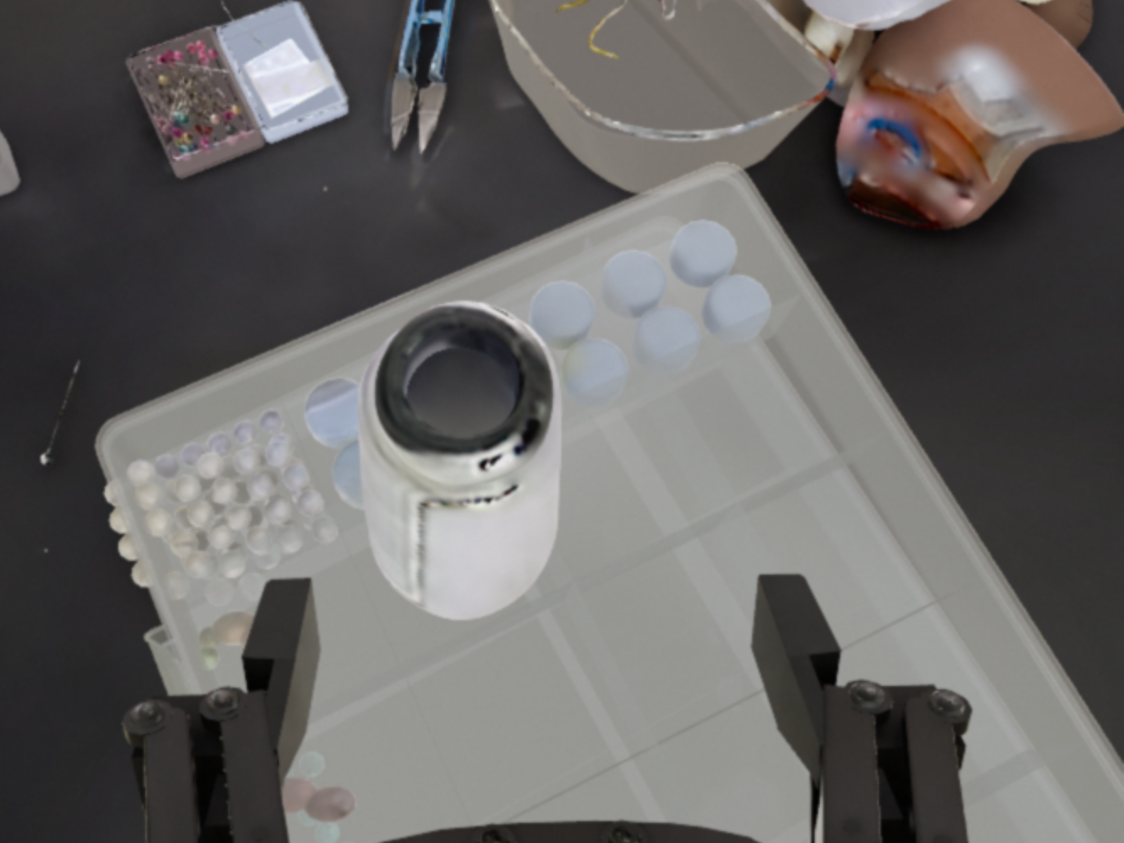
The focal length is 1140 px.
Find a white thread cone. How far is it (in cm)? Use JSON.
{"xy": [465, 517], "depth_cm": 23.1}
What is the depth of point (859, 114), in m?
0.455
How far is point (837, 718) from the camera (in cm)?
15.3
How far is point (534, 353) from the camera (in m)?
0.221
